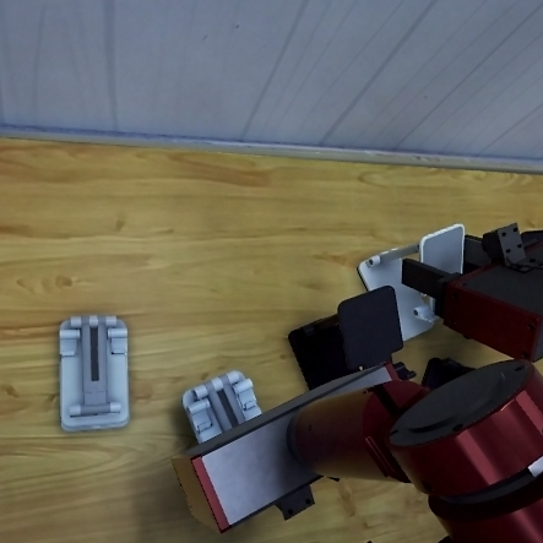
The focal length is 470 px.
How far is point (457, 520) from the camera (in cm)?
15.4
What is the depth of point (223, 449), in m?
0.27
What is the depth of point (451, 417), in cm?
15.3
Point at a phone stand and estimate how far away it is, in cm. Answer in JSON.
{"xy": [102, 387], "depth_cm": 45.5}
